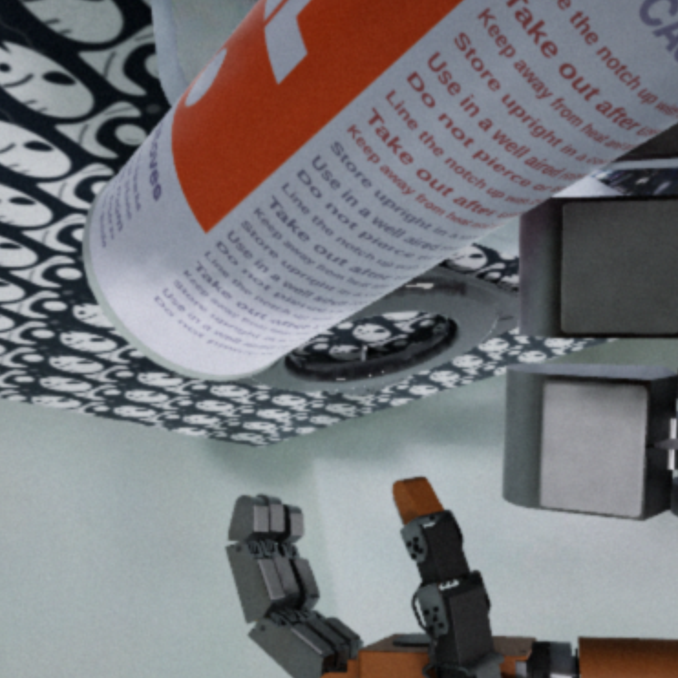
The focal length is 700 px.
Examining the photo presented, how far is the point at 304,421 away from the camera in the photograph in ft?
2.60

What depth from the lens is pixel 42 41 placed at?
251 millimetres

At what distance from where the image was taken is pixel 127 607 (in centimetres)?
66.6

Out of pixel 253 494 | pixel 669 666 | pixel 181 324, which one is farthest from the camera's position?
pixel 253 494

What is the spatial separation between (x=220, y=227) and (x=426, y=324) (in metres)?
0.45

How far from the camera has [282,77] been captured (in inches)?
4.62

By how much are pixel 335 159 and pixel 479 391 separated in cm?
84.0

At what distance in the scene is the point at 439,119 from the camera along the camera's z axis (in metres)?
0.10

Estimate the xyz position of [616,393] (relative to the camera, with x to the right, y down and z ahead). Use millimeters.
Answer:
(54, 11, 133)

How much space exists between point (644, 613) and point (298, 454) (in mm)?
492

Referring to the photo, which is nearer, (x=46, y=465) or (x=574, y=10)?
(x=574, y=10)

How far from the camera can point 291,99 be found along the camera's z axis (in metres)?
0.12

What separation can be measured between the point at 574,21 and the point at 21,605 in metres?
0.62

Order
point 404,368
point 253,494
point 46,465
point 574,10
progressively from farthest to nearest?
1. point 253,494
2. point 46,465
3. point 404,368
4. point 574,10

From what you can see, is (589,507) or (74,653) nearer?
(589,507)

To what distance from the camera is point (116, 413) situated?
64.8cm

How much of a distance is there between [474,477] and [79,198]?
688 mm

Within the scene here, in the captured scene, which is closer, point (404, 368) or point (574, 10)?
point (574, 10)

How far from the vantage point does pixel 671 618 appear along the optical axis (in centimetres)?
75.3

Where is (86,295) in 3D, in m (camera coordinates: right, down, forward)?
(-0.150, -0.026, 0.429)

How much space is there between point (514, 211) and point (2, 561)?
58.0 centimetres

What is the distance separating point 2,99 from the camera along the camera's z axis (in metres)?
0.27

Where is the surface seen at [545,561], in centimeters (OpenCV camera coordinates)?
(25.3, 27.3, 83.6)
